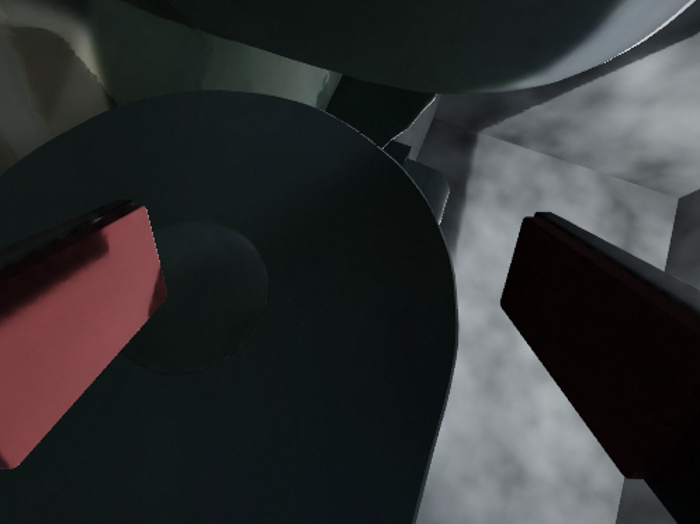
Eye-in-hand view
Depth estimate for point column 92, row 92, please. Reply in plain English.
Point column 92, row 92 is at a depth of 12.4 centimeters.

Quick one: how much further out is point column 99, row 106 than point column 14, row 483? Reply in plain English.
Behind point column 14, row 483, at a greater camera distance, sits point column 99, row 106, by 5.1 centimeters.

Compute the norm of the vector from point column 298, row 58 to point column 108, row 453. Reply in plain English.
Point column 108, row 453 lies at a distance from point column 298, row 58 of about 15.9 centimeters.

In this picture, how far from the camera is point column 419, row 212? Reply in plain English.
In camera coordinates, point column 419, row 212 has a depth of 10.6 centimeters.

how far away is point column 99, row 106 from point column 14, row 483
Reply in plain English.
Straight-line distance, point column 14, row 483 to point column 99, row 106: 12.6 centimeters.

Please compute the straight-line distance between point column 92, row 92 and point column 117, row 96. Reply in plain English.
Point column 92, row 92 and point column 117, row 96 are 1.1 centimeters apart.

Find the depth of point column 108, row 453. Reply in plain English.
Point column 108, row 453 has a depth from the camera of 8.0 centimeters.

